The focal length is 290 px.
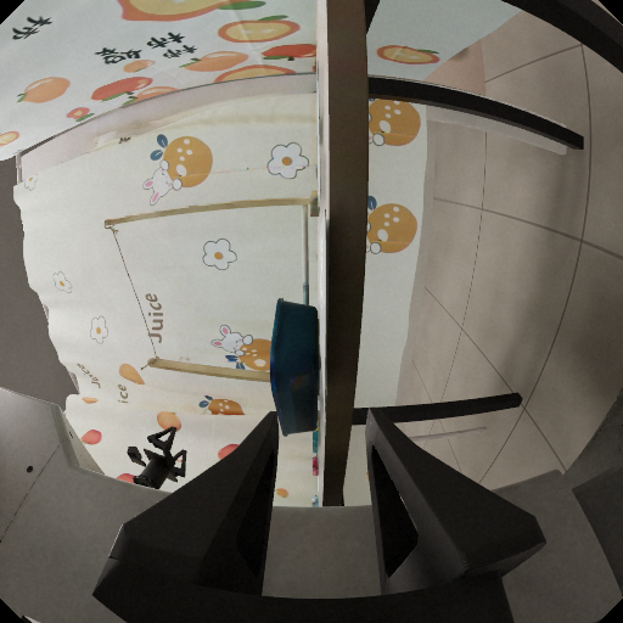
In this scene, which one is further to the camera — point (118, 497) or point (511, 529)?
point (118, 497)

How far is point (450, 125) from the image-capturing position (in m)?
1.238

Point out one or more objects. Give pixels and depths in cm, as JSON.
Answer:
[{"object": "wooden clothesline stand", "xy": [162, 212], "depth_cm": 50.1}]

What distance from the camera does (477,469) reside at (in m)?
1.055

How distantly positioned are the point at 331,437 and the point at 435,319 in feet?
5.559

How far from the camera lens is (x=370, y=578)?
104 mm

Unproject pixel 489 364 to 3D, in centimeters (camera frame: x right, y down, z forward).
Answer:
(76.2, 22.6, 107.3)

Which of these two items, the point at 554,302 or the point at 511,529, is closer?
the point at 511,529

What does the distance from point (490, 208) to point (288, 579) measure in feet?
4.346

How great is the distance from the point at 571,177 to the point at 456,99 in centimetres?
45.0

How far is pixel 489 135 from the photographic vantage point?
3.008 ft

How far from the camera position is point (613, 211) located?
0.411 m

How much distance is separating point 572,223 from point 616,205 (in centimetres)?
17.7

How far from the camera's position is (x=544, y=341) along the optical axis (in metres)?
0.734

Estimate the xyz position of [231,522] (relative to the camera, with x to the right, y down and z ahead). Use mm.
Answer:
(-17, 44, 48)

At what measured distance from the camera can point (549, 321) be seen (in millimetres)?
712

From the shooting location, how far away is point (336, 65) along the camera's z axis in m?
0.097

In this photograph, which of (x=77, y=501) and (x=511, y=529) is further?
(x=77, y=501)
